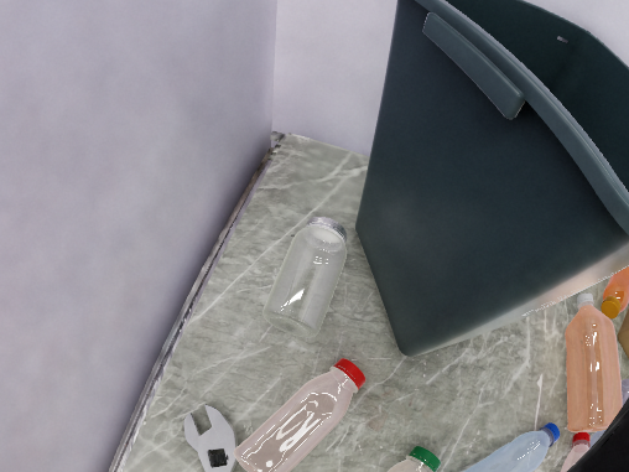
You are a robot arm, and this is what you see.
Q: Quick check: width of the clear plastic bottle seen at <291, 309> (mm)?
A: 69 millimeters
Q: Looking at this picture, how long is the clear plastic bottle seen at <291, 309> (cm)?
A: 13.7 centimeters
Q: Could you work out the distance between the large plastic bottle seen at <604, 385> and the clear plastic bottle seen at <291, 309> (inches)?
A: 17.9 inches
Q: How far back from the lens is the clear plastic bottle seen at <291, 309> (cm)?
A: 36.1 centimeters
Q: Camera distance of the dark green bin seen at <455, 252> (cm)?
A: 24.1 centimeters
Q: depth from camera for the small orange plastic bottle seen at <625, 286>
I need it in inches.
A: 15.6 inches
